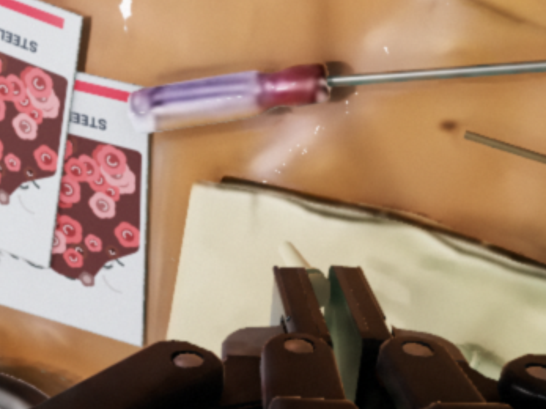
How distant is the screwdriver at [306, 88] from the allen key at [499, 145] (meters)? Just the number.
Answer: 0.06
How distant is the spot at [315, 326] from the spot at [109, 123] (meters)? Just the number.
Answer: 0.13
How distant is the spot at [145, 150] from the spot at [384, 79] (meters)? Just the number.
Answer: 0.08
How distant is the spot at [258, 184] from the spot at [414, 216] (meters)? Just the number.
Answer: 0.05
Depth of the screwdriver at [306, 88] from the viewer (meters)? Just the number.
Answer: 0.22
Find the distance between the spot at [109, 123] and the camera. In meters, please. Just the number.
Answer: 0.25
